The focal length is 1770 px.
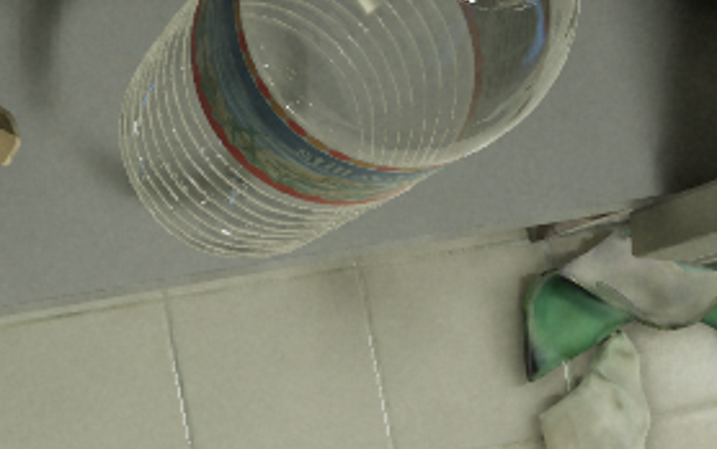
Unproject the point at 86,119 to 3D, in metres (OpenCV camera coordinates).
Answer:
(-0.070, -0.027, 0.453)

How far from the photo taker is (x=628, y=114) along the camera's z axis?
1.646ft

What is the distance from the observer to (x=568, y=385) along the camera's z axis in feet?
3.284

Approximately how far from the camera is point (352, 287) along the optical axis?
0.971 meters

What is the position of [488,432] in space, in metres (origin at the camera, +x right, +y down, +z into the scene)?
(0.072, 0.115, 0.981)

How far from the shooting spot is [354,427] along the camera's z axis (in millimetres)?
958

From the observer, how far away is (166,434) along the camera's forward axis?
36.43 inches

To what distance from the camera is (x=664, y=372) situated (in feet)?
3.346

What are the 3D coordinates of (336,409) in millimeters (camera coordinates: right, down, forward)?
(-12, 100, 956)

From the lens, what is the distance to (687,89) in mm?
509

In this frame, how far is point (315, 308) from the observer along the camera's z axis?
96.2cm

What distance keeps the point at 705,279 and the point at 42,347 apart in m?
0.373

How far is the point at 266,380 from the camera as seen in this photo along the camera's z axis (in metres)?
0.947
